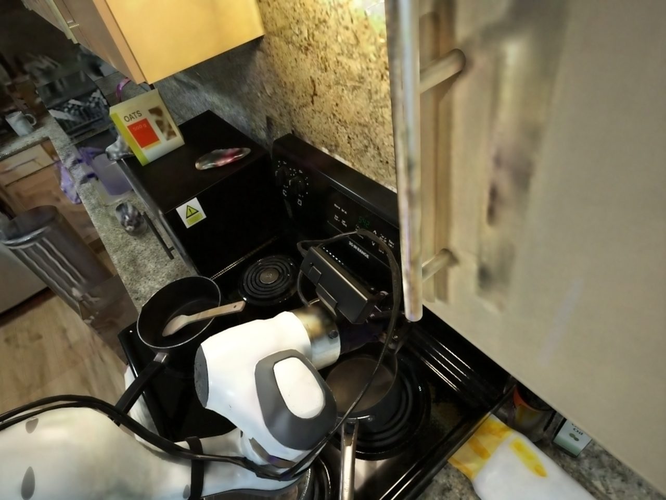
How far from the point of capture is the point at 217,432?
841 mm

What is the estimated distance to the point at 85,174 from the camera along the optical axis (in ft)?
6.092

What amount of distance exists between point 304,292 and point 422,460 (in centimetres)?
48.9

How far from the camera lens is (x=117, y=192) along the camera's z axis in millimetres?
2022

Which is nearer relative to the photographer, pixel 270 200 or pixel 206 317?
pixel 206 317

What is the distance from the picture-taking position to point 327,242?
2.192ft

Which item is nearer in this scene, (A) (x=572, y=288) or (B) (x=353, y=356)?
(A) (x=572, y=288)

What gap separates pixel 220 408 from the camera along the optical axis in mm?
439

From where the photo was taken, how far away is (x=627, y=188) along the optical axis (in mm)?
146

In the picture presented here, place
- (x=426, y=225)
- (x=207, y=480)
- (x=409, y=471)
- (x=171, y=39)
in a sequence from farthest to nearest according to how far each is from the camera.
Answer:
(x=171, y=39), (x=409, y=471), (x=207, y=480), (x=426, y=225)

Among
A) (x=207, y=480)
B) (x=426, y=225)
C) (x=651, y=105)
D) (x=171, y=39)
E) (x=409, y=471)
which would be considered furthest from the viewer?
(x=171, y=39)

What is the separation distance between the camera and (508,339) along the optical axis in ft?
0.862

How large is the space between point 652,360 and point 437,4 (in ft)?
0.595

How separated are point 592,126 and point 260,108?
1153 mm

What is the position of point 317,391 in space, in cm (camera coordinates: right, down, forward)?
(-1.7, 15.5, 43.9)

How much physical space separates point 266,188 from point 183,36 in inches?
18.52

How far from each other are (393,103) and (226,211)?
1.040 metres

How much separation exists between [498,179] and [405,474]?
690 mm

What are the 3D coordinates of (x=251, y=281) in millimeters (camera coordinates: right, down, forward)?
(-234, 91, 1153)

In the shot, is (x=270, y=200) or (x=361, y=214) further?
(x=270, y=200)

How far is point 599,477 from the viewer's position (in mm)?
714

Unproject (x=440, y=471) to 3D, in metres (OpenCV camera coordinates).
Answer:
(0.205, 0.422, 0.765)

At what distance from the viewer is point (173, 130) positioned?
4.018 feet
